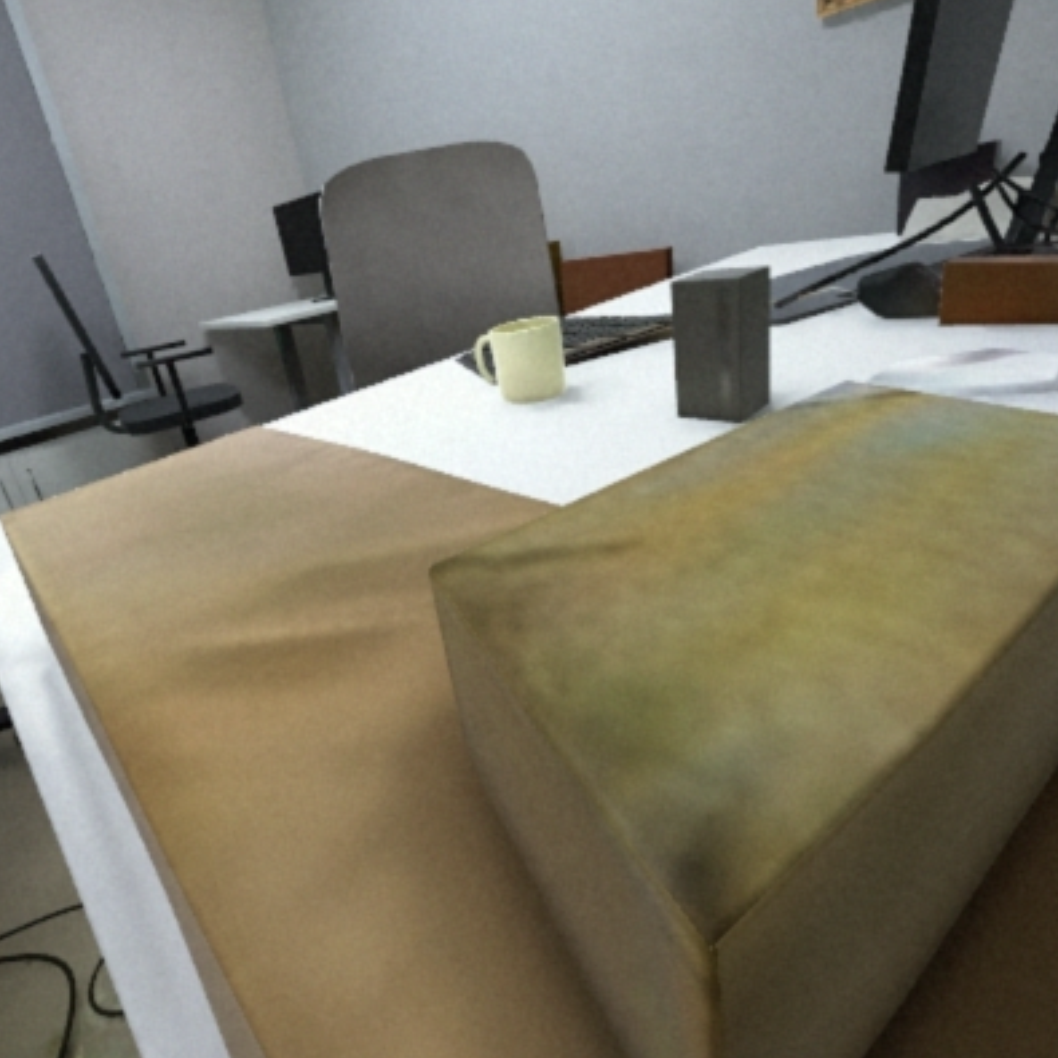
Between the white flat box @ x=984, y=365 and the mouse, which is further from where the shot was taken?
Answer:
The mouse.
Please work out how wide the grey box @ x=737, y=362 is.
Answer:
~0.082 m.
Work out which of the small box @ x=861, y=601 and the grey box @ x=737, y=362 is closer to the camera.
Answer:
The small box.
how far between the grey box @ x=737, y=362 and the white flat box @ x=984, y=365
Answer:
~0.213 m.
